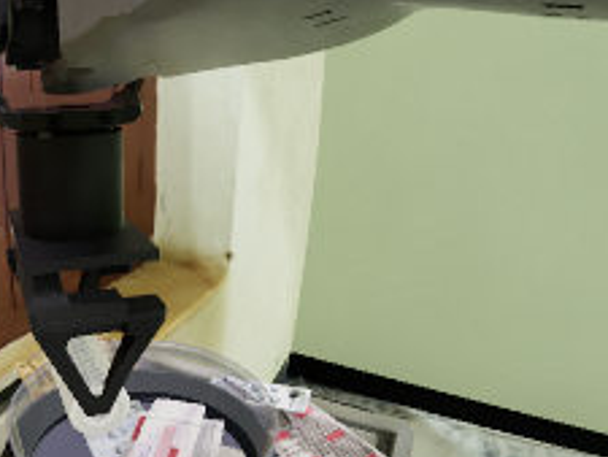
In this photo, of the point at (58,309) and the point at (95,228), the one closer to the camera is the point at (58,309).
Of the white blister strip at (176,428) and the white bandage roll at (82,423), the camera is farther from the white blister strip.
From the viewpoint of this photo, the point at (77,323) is 8 inches away.
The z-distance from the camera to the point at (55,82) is 8 inches.
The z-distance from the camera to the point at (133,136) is 36 inches.
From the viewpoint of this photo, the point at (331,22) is 6 inches away.
